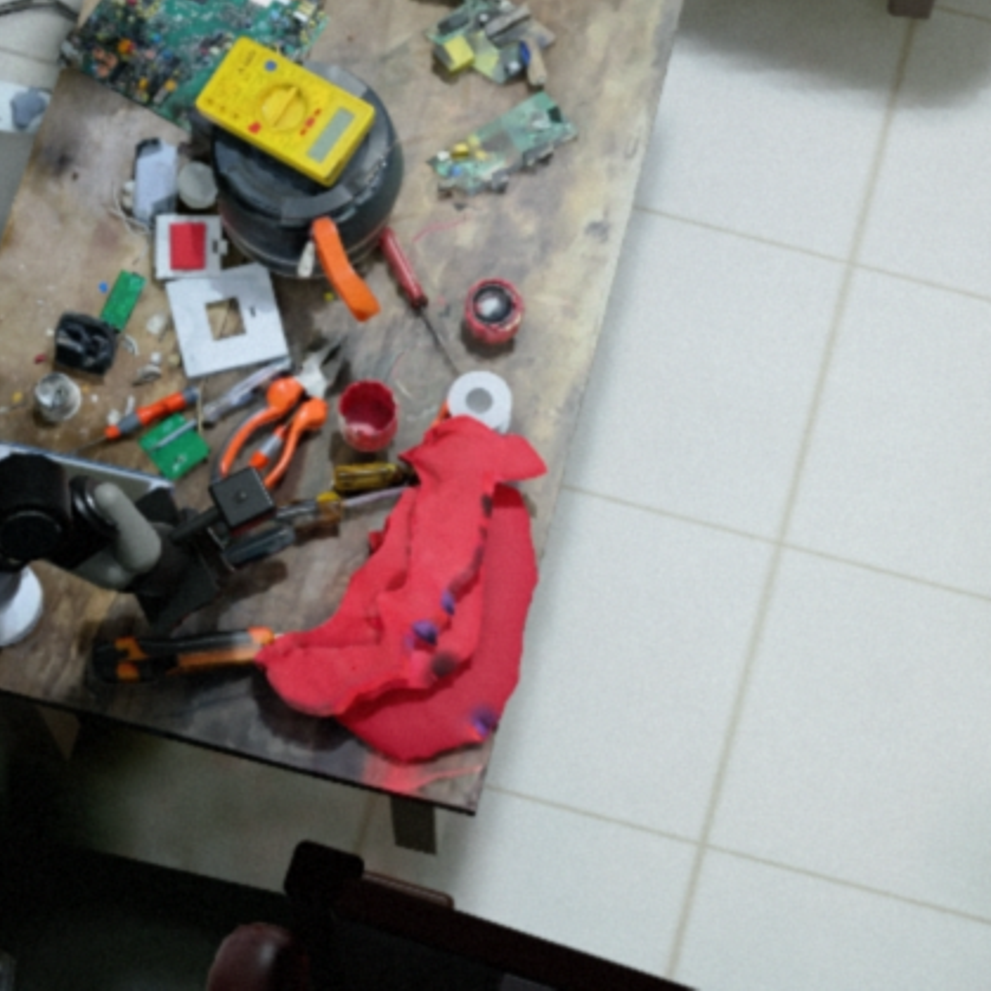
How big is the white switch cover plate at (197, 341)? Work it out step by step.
True span ≈ 8.8 cm
Edge pixels: (175, 332), (276, 309)
Span in pixels = √((276 - 175)² + (332 - 309)²) = 104 px
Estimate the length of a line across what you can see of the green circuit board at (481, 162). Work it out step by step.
True span ≈ 13.2 cm
Edge pixels: (437, 189), (563, 113)
Span in pixels = √((563 - 437)² + (189 - 113)²) = 147 px
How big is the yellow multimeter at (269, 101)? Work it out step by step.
True span ≈ 13.5 cm
Edge pixels: (215, 71), (354, 149)
Span in pixels = √((354 - 215)² + (149 - 71)²) = 159 px
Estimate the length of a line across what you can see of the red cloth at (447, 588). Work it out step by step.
True span ≈ 27.2 cm
Edge pixels: (348, 728), (541, 458)
Span in pixels = √((541 - 348)² + (728 - 458)²) = 332 px
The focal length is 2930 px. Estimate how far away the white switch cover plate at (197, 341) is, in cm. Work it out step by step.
Distance from the camera = focal length · true span / span in pixels = 2930 · 8.8 / 104 = 247.9 cm
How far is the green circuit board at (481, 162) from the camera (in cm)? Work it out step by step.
Distance from the camera = focal length · true span / span in pixels = 2930 · 13.2 / 147 = 263.1 cm
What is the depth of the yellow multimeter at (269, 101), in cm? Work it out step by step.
Distance from the camera = focal length · true span / span in pixels = 2930 · 13.5 / 159 = 248.8 cm
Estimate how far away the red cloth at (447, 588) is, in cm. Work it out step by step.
Distance from the camera = focal length · true span / span in pixels = 2930 · 27.2 / 332 = 240.0 cm
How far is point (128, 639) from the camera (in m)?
2.39
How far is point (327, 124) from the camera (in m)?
2.42
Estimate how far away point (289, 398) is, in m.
2.47
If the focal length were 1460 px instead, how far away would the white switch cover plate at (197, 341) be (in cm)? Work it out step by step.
Distance from the camera = focal length · true span / span in pixels = 1460 · 8.8 / 104 = 123.5 cm
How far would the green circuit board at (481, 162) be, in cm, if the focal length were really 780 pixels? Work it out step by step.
Distance from the camera = focal length · true span / span in pixels = 780 · 13.2 / 147 = 70.0 cm
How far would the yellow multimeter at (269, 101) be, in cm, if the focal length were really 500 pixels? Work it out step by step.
Distance from the camera = focal length · true span / span in pixels = 500 · 13.5 / 159 = 42.5 cm
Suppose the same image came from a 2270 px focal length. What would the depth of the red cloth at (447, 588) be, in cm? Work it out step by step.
Distance from the camera = focal length · true span / span in pixels = 2270 · 27.2 / 332 = 186.0 cm
